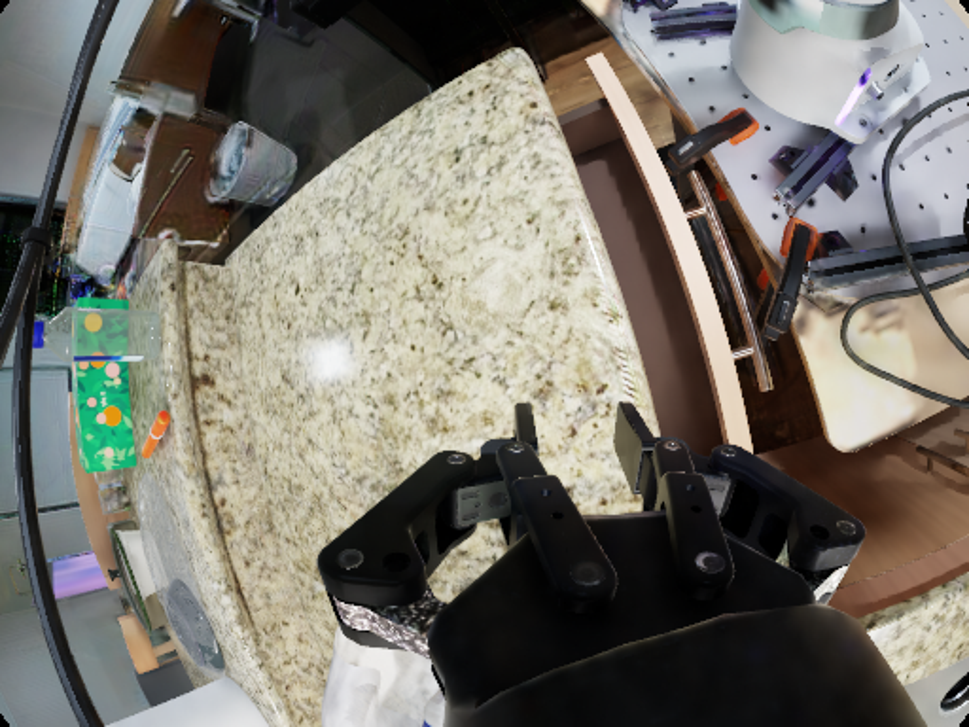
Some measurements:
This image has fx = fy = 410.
tell me up or down in the wrist image to point at point 606,334 up
How far does the arm still need to advance before the fingertips are even with point 778,141 (centimeters)? 17.3
side-to-side offset of point 498,124 from fingertips
[centimeters] Positive means right. -3.4
